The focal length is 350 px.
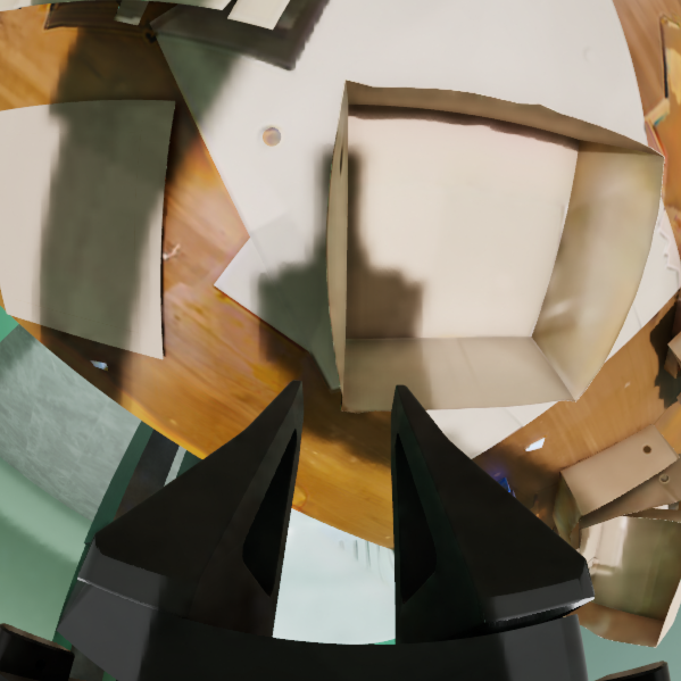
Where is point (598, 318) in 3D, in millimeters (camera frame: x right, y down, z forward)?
(155, -13, 169)

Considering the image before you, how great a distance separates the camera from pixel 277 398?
9.0 centimetres

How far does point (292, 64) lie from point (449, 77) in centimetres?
8.6

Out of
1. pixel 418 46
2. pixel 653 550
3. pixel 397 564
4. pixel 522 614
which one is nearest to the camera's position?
pixel 522 614

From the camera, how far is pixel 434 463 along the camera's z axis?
0.063 metres

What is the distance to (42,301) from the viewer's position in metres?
0.223

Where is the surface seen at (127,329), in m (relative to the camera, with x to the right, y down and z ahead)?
(-0.167, -0.009, 0.239)

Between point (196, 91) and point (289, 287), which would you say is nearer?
point (196, 91)

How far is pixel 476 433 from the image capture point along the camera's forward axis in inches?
11.76

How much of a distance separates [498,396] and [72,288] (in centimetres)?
31.7

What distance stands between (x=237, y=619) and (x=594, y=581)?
52.9cm

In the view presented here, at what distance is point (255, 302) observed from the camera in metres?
0.231

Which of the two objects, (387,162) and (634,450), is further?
(634,450)

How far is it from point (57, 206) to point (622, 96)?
0.396 meters

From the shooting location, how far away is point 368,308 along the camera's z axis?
0.227m

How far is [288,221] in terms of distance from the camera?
19.8cm

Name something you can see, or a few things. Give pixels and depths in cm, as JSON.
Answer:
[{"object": "open cardboard box", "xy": [528, 295], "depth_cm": 21.9}]

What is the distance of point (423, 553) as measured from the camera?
0.260 feet
